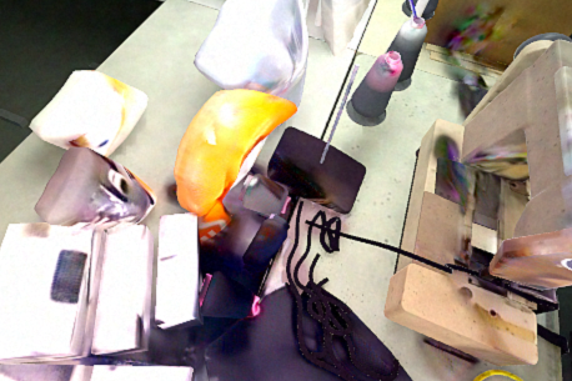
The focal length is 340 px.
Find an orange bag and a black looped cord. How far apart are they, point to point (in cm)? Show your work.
Orange bag: at (231, 151), depth ≈ 61.7 cm
Black looped cord: at (320, 299), depth ≈ 66.0 cm
Offset across the image ≈ 33.4 cm
Depth offset = 66.0 - 61.7 = 4.3 cm
Total distance = √(offset across the image² + depth offset²) = √(33.4² + 4.3²) = 33.7 cm
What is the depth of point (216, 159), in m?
0.616
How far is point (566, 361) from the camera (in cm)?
106.9
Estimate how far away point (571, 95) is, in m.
0.489
